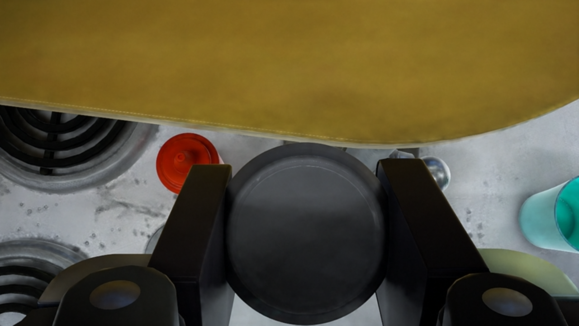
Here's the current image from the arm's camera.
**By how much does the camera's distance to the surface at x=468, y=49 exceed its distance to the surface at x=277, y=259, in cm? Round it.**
about 8cm

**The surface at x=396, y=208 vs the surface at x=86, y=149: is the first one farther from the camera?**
nope

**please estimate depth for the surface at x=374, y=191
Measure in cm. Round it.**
about 9cm

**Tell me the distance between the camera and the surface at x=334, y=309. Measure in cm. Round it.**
about 9cm

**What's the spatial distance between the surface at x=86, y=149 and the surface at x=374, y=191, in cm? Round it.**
about 35cm

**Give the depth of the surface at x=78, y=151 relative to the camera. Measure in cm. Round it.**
about 41cm

